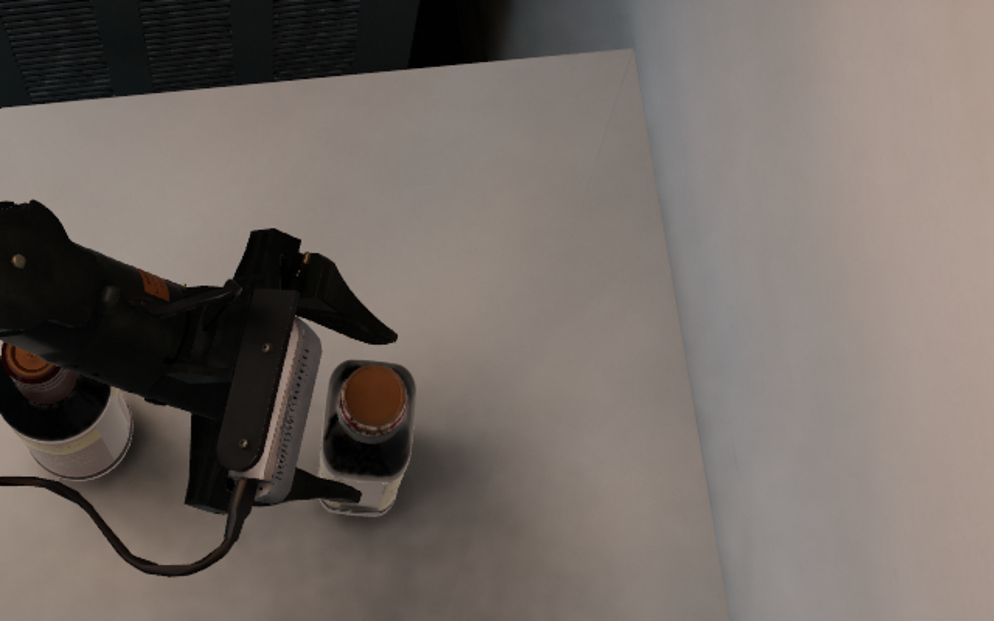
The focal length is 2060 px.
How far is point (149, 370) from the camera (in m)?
0.96
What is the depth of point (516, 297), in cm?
130.0
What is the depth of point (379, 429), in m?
1.04
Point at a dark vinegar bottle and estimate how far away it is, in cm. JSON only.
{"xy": [376, 421], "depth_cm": 102.8}
